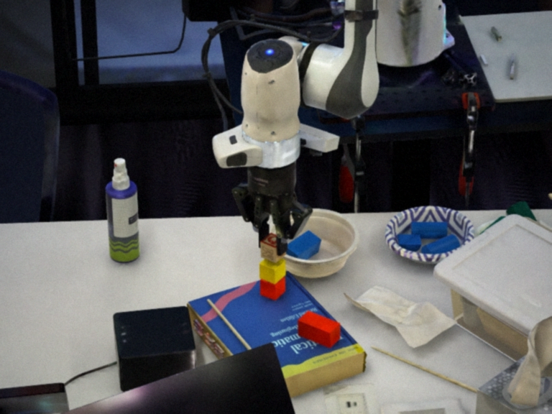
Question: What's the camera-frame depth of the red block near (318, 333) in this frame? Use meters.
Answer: 2.95 m

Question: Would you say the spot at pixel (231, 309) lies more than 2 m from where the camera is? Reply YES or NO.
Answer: YES

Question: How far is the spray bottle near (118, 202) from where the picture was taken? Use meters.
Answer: 3.14 m

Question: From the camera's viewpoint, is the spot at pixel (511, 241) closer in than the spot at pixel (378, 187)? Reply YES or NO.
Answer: YES

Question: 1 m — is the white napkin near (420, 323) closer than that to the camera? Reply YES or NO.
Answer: NO

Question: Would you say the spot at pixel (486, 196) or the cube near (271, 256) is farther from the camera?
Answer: the spot at pixel (486, 196)

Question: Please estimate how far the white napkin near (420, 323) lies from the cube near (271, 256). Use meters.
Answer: 0.26 m

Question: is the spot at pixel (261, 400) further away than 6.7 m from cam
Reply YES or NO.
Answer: NO

